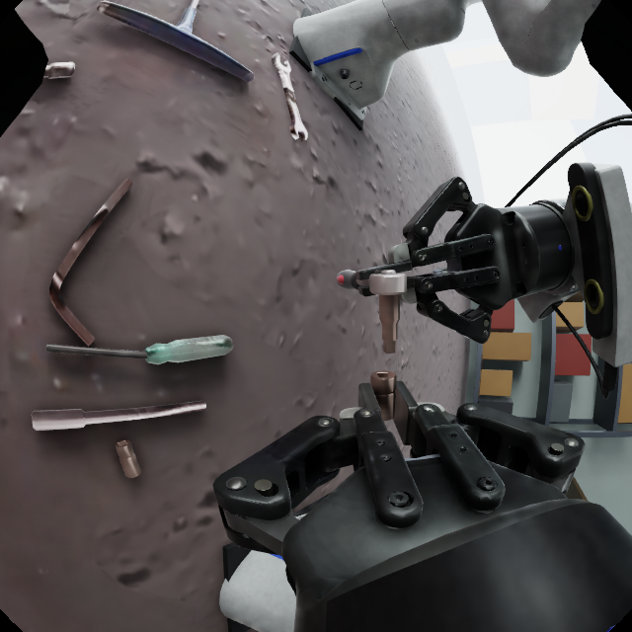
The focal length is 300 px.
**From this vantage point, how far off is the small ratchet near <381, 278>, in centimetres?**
15.5 cm

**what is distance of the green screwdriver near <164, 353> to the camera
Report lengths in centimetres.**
18.1 cm

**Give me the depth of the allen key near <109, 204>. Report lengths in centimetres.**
15.1 cm

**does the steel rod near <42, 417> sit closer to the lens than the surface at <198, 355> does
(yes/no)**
Yes

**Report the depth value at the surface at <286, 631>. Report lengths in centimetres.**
16.8 cm

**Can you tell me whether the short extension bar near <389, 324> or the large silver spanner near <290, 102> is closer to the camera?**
The short extension bar

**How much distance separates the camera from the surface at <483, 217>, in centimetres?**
19.0 cm

